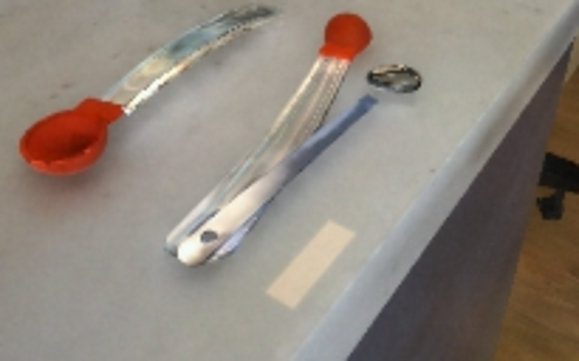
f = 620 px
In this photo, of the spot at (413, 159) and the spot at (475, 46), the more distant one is the spot at (475, 46).
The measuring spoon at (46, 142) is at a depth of 8.6 inches.
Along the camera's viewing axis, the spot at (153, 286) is 7.3 inches out.
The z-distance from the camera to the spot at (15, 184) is 8.6 inches.
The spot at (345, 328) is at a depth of 7.4 inches.
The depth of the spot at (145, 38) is 10.6 inches.
